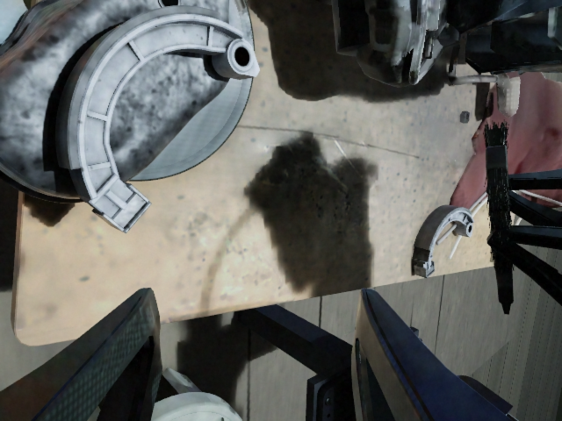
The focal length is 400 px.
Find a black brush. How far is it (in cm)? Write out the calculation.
Pixel: (502, 211)
Opposite edges: (495, 124), (499, 226)
Span in the image = sqrt((499 - 495)**2 + (226 - 124)**2) = 102 px
Actual span ~ 6.3 cm
Distance from the camera = focal length * actual span / span in the image = 400 * 6.3 / 102 = 24.7 cm
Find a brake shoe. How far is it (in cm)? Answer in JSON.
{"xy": [114, 52], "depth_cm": 18.4}
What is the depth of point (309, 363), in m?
0.58
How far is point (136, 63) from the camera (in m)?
0.20
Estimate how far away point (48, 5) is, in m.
0.22
